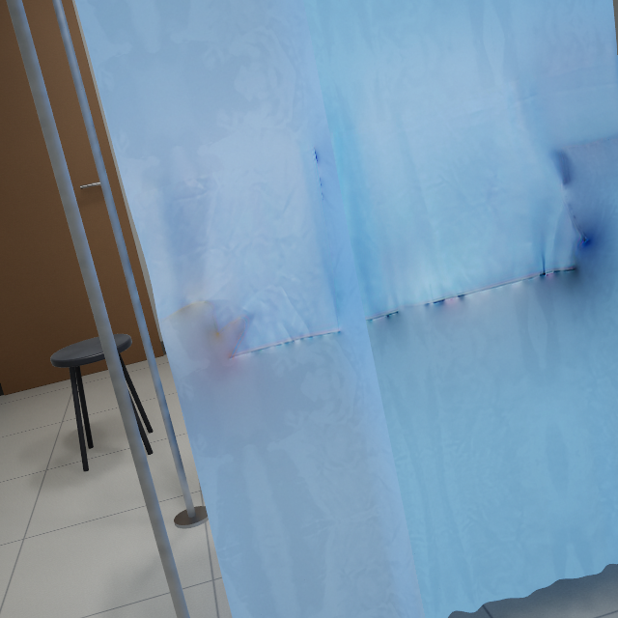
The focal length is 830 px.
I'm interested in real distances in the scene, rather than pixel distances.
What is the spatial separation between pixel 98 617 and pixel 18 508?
0.962 metres

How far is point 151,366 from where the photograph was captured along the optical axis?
249.4 cm

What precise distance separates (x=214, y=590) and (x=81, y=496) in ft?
3.215

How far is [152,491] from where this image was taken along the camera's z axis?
4.992 feet

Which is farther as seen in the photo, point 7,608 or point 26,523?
point 26,523

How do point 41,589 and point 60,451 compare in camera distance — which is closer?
point 41,589

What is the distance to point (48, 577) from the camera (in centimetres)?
244.4

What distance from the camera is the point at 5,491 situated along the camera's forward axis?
3.190 metres

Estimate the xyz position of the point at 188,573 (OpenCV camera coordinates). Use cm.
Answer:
(-33.6, 73.7, 230.4)

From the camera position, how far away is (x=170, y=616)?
2.112m

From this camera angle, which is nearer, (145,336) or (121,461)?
(145,336)

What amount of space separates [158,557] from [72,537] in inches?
16.09

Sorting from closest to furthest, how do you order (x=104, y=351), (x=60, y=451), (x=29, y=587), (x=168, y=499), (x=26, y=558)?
(x=104, y=351) → (x=29, y=587) → (x=26, y=558) → (x=168, y=499) → (x=60, y=451)

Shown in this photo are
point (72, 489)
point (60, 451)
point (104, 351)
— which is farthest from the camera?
point (60, 451)

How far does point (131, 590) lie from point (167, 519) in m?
0.392

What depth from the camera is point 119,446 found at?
3.407m

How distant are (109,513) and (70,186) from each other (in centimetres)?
168.6

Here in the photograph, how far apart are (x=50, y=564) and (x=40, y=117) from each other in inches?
64.36

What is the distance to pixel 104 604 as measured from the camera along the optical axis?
2.232 metres

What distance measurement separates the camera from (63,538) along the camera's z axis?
2.682 metres

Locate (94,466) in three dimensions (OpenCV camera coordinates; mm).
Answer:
(-844, 621, 3243)

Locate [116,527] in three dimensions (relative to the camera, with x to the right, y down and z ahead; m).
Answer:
(-0.625, 0.709, 2.677)

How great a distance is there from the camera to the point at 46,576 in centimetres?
245.2
